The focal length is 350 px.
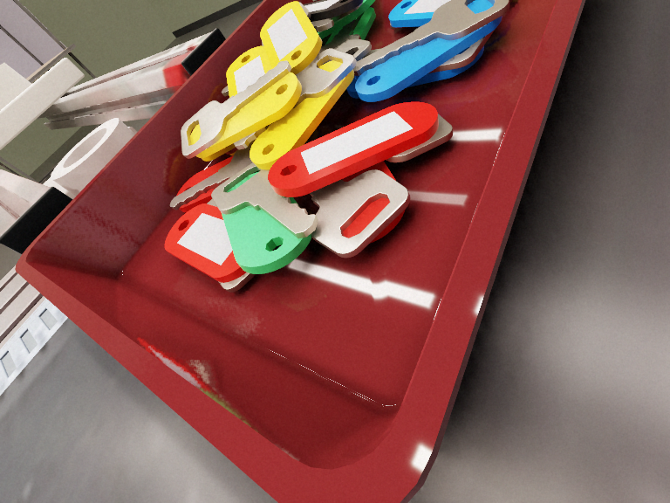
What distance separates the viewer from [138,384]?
100 millimetres

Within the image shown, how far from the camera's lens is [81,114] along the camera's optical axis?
374mm

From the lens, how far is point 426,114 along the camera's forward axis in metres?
0.093

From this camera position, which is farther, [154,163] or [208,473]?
[154,163]

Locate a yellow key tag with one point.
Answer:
[247,117]

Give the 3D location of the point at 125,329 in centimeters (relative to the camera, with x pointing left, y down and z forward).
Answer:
(4.1, 1.5, 6.8)

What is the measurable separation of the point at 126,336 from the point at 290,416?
3.7 cm

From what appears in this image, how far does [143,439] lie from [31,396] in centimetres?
6.9

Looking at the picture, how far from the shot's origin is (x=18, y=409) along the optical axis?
0.398 feet

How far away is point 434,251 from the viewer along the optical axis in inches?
3.00

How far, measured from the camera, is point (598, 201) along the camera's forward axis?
69mm

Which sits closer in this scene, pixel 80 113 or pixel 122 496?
pixel 122 496

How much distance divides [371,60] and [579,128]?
69 millimetres

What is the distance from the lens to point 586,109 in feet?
0.272

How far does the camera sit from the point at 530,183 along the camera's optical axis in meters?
0.078

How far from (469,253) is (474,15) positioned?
9.8 cm

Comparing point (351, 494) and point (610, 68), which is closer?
point (351, 494)

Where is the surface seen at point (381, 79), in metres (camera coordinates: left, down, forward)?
(-0.015, -0.056, 0.112)
